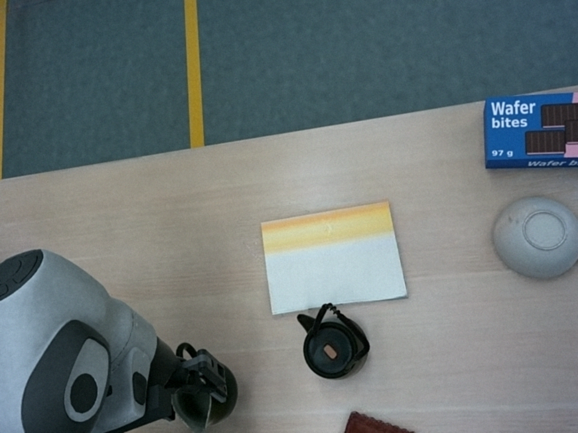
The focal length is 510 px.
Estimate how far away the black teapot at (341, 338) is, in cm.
75.7
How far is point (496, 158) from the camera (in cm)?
70.7
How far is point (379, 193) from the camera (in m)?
0.795
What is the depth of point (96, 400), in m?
0.445
